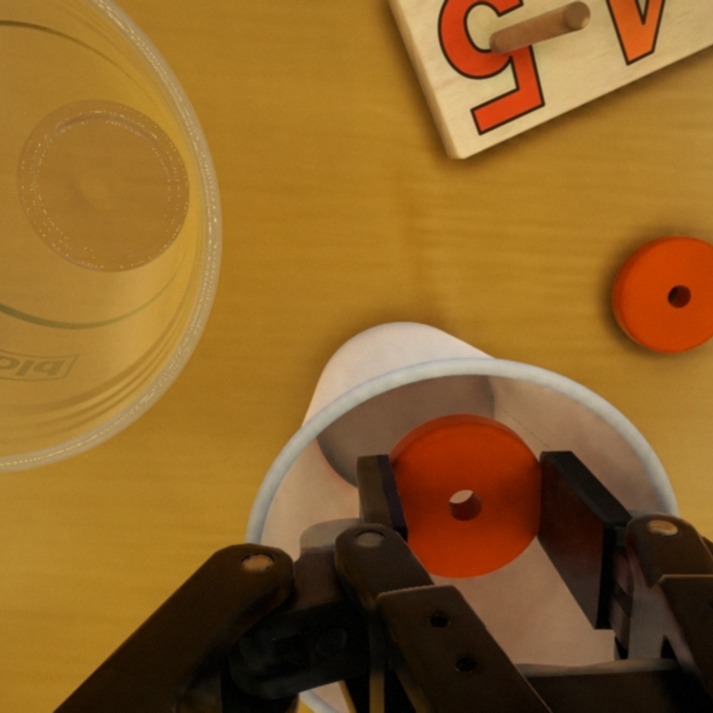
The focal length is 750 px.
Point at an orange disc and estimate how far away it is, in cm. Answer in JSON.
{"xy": [704, 282], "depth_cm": 24.1}
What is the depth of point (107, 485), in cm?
25.7
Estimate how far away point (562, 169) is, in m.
0.240
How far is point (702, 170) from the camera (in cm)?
24.2
